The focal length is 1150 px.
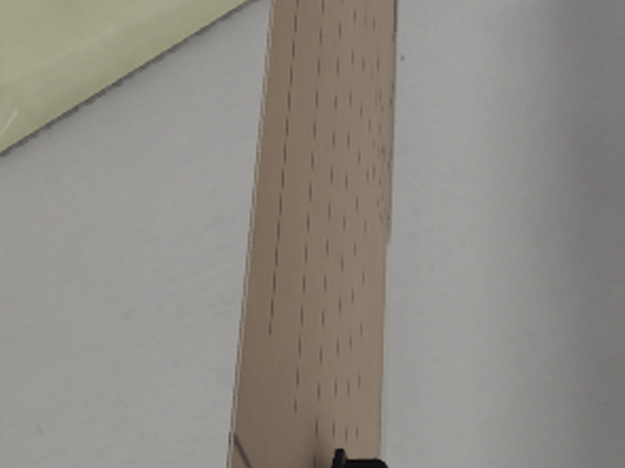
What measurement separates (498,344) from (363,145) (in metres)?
0.120

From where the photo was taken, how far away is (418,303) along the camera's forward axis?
0.248m

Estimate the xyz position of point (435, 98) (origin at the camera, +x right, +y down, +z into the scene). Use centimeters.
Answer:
(2.9, -3.3, 27.5)

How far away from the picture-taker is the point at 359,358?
0.125 metres

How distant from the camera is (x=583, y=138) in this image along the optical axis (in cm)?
26.5

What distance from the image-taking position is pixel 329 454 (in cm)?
9.4

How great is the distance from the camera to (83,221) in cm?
26.8

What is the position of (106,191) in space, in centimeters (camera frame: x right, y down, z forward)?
(-4.7, -1.0, 27.1)

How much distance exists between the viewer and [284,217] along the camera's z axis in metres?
0.069

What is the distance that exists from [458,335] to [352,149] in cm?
13.3

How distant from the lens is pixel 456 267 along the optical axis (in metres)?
0.251

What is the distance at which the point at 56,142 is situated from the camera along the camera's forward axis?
0.917 ft

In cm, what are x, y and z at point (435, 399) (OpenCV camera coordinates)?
(2.5, 3.4, 23.7)

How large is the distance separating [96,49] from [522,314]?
122 millimetres

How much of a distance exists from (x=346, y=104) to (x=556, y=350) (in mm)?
143

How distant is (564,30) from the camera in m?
0.281
